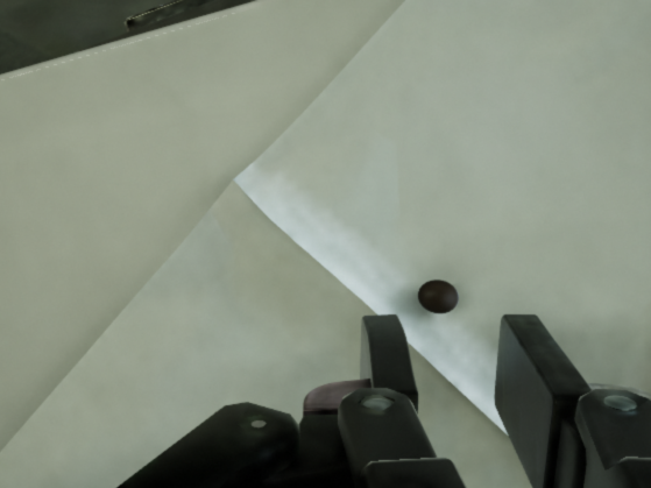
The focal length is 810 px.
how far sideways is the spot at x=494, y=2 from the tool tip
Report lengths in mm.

10 mm to the right

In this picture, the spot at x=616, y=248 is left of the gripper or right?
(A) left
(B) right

(B)

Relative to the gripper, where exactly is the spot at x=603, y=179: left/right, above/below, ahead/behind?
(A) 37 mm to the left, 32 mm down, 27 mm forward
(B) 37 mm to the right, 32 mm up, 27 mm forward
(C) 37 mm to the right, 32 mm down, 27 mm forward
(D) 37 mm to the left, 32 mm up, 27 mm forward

(B)

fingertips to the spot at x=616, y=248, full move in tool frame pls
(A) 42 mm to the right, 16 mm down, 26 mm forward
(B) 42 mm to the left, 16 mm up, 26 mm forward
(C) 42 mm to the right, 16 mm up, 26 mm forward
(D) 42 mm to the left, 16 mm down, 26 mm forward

(C)

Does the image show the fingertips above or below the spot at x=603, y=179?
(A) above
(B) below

(B)

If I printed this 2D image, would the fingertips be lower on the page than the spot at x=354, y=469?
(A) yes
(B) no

(B)

